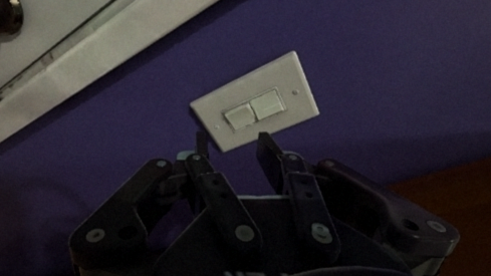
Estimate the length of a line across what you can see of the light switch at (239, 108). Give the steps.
Physical size ≈ 12.3 cm
Edge pixels: (202, 124), (307, 82)
Size in pixels = √((307 - 202)² + (124 - 82)²) = 113 px
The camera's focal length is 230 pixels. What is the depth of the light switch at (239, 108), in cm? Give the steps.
Distance from the camera = focal length × physical size / size in pixels = 230 × 12.3 / 113 = 25.0 cm
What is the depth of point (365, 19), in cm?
21.6
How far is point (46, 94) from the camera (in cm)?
26.1
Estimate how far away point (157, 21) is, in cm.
21.1
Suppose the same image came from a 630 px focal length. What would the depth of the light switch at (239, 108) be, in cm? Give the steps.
Distance from the camera = focal length × physical size / size in pixels = 630 × 12.3 / 113 = 68.6 cm
